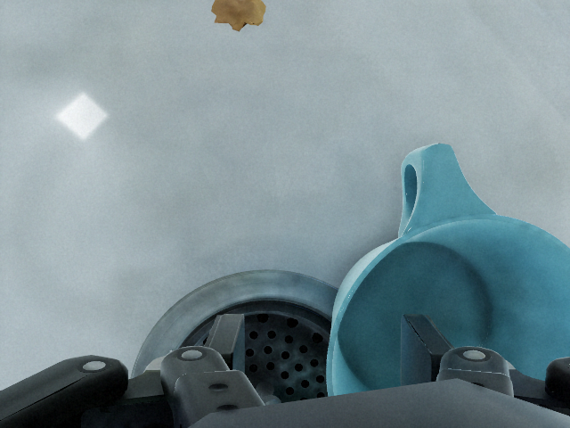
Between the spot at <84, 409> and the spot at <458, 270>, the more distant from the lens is the spot at <458, 270>.
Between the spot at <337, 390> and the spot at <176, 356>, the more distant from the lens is the spot at <337, 390>.
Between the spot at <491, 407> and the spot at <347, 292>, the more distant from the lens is the spot at <347, 292>.
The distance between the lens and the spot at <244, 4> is 0.25 metres.
